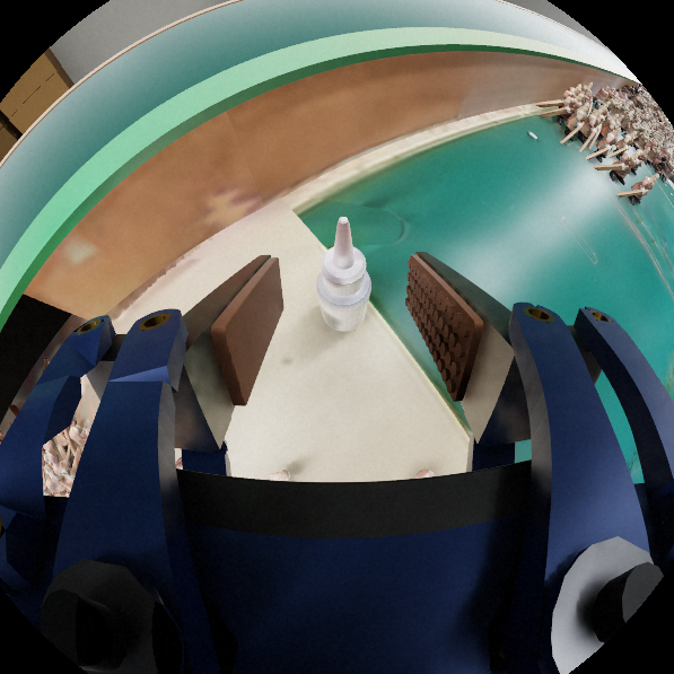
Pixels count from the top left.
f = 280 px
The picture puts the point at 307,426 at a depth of 146 mm.
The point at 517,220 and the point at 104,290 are 309 mm apart.
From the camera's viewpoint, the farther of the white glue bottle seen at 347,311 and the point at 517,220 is the point at 517,220.
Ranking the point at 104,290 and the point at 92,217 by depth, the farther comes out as the point at 104,290.
